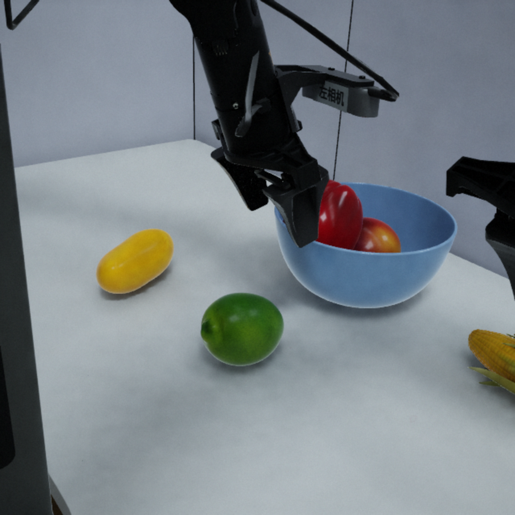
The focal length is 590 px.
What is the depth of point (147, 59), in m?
1.106
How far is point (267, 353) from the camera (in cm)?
54.9
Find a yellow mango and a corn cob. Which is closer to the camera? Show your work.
Yellow mango: pixel (117, 264), depth ≈ 62.7 cm
Corn cob: pixel (493, 357), depth ≈ 54.5 cm
Compare the depths: 54.5 < 62.7
Closer to the camera: corn cob
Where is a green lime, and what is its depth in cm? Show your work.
Position in the image: (253, 317)
Endpoints: (201, 329), (284, 329)
Size in pixels = 284 - 201 = 83 px
Physical size ≈ 8.0 cm
Distance = focal length * physical size / size in pixels = 590 * 8.0 / 83 = 56.9 cm
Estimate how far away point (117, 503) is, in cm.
42.1
